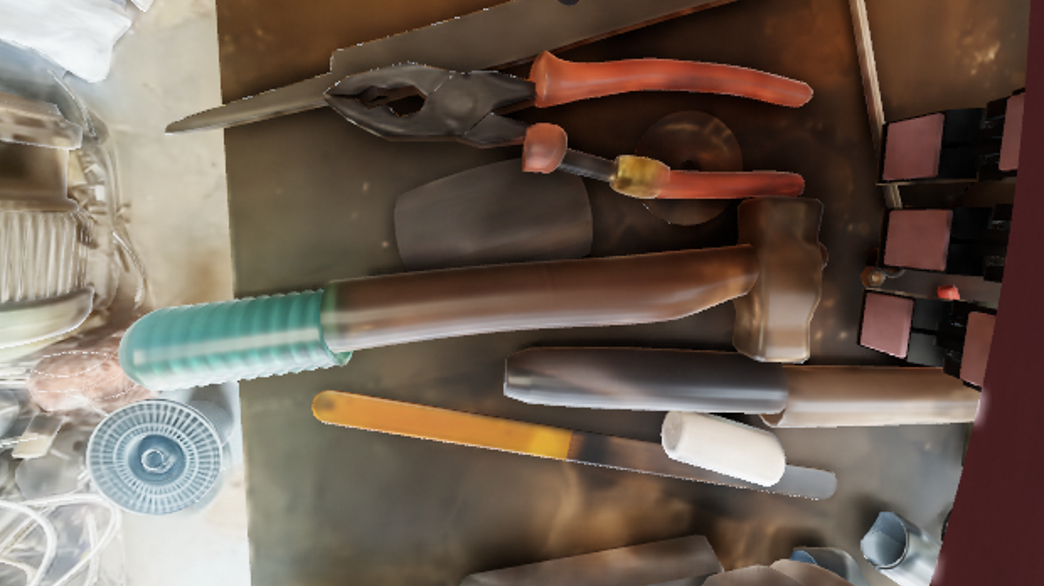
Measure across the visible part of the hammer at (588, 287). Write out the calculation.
Actual span ≈ 27.5 cm
Opposite edges: (165, 306), (821, 277)
Span in pixels = √((821 − 165)² + (306 − 277)²) = 657 px
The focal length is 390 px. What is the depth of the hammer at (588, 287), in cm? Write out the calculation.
Depth = focal length × actual span / span in pixels = 390 × 27.5 / 657 = 16.3 cm
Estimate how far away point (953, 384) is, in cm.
18.1
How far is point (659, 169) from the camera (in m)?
0.168
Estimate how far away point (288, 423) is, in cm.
18.7
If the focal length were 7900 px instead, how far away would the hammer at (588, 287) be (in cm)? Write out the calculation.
Depth = focal length × actual span / span in pixels = 7900 × 27.5 / 657 = 330.7 cm
